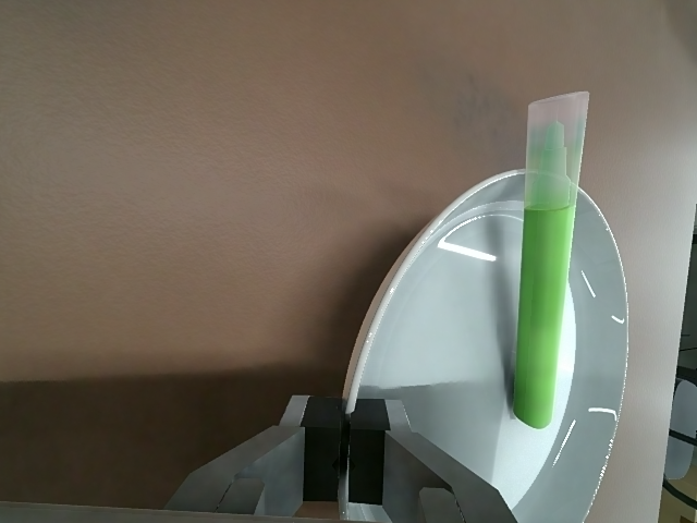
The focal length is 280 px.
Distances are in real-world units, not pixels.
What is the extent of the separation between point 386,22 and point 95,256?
0.179 m

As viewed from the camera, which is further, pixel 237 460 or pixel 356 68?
pixel 356 68

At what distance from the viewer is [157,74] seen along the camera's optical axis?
0.348 feet

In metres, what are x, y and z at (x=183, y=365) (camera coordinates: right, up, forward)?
(-0.068, -0.043, 0.114)

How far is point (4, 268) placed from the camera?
90 millimetres

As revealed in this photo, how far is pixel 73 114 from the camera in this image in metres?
0.096

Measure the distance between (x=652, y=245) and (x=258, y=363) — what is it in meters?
0.485

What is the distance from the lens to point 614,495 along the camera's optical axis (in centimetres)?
32.7

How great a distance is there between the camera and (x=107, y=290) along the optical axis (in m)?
0.102

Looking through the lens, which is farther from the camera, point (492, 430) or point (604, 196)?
point (604, 196)

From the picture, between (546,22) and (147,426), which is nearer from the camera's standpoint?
(147,426)

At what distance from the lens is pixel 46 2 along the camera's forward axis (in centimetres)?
9.2

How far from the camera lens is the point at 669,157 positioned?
14.41 inches

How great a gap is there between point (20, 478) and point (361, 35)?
230 millimetres

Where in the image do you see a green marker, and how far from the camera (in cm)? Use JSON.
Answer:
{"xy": [549, 253], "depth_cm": 10.0}

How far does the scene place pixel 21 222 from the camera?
91 mm

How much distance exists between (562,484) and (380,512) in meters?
0.121

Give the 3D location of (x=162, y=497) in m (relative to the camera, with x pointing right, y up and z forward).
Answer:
(-0.075, -0.095, 0.113)
